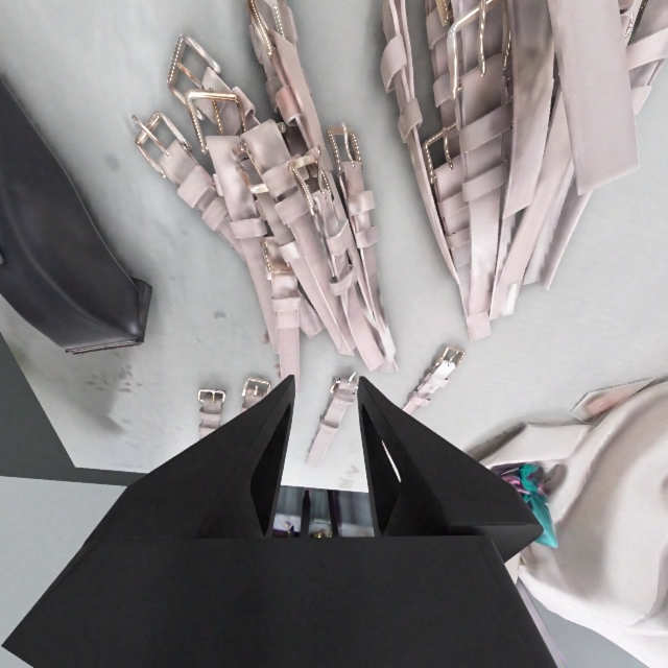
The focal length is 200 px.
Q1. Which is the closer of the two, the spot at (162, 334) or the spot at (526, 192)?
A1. the spot at (526, 192)

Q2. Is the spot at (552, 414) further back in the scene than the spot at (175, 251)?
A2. yes

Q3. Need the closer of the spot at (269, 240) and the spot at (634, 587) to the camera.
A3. the spot at (269, 240)

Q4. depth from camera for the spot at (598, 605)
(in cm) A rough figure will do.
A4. approximately 22 cm

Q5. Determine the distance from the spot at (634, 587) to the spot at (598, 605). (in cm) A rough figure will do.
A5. approximately 4 cm

